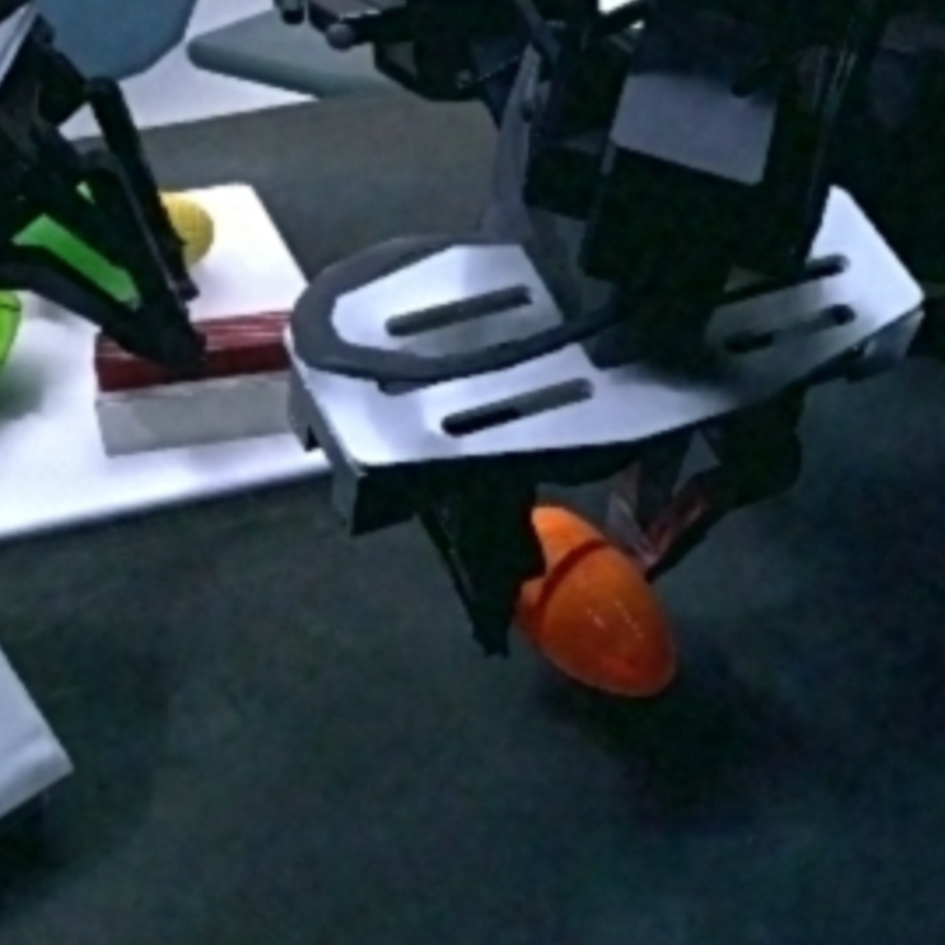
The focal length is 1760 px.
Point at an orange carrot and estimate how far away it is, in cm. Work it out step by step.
Location: (631, 656)
Edges: (560, 581), (664, 685)
Size in pixels = sqrt((664 - 560)^2 + (685 - 581)^2) = 147 px
True size ≈ 4.0 cm
Distance from the camera = focal length * true size / size in pixels = 1760 * 4.0 / 147 = 47.9 cm
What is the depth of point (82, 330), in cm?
68.9
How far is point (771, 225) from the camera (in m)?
0.332
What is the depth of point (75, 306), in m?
0.554
